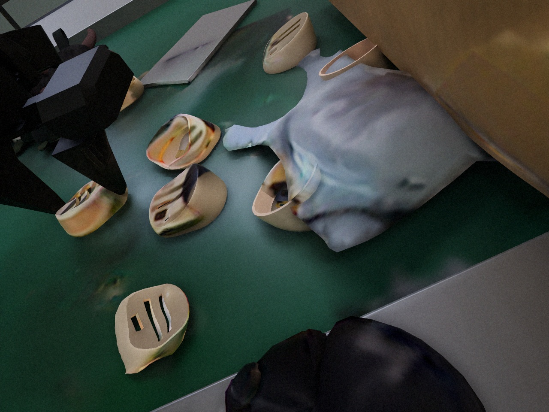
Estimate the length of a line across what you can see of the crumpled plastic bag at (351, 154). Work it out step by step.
Actual size ≈ 10.7 cm
Opposite edges: (293, 214), (420, 84)
Size in the image = √((420 - 293)² + (214 - 84)²) = 182 px
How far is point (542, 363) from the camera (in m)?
0.139
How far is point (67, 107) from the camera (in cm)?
24.0
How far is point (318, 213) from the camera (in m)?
0.221
